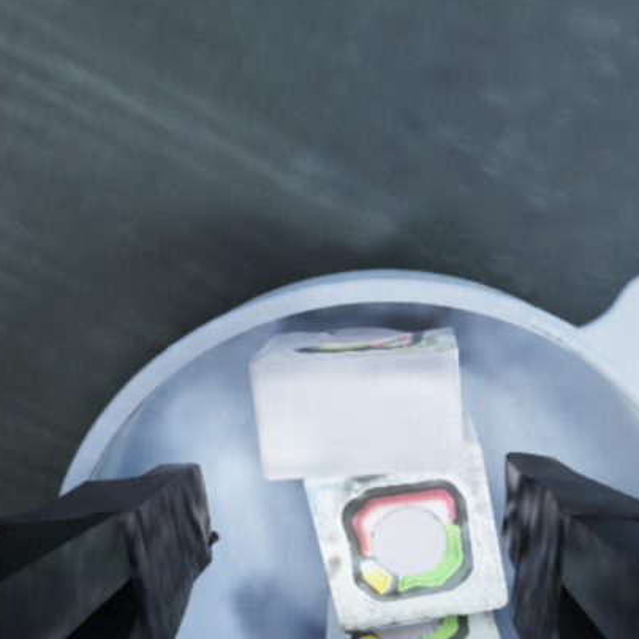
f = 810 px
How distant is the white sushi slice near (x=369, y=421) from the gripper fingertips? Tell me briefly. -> The white sushi slice near (x=369, y=421) is located 1.7 cm from the end effector's fingertips.
